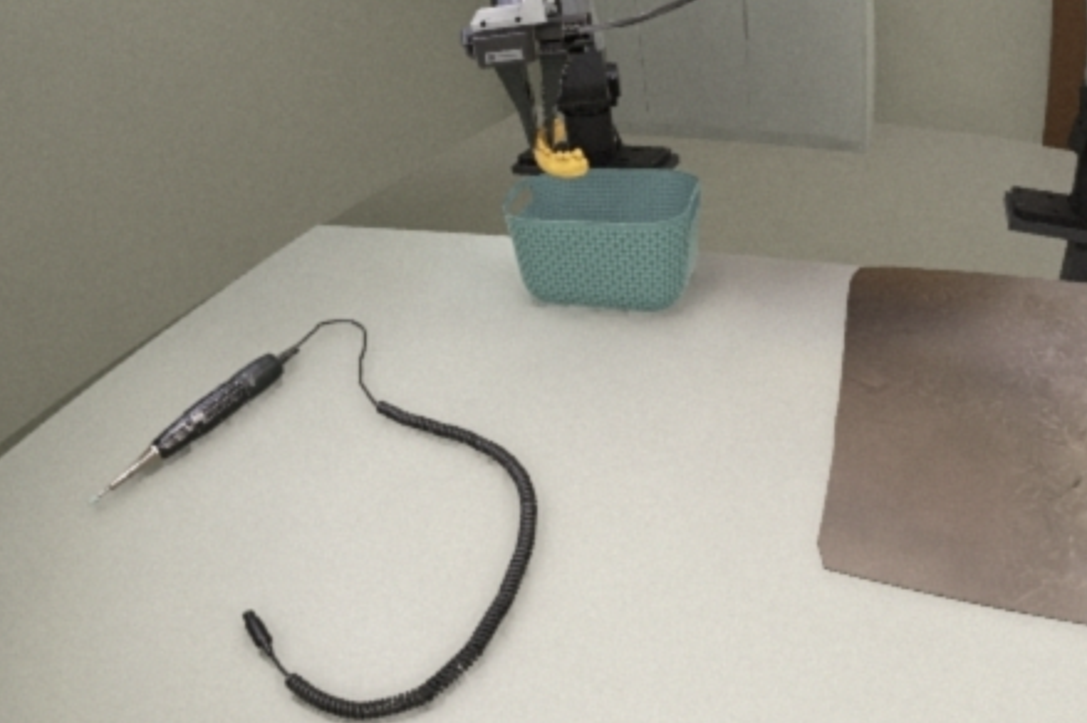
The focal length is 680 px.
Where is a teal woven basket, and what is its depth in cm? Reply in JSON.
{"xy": [645, 251], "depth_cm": 51.3}
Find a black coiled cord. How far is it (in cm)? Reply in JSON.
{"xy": [496, 605], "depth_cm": 32.6}
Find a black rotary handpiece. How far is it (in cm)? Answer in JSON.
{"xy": [224, 399], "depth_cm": 51.5}
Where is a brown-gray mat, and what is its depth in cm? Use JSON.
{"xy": [1063, 464], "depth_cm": 31.6}
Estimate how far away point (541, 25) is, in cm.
44.2
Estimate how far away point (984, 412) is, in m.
0.37
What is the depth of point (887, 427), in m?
0.39
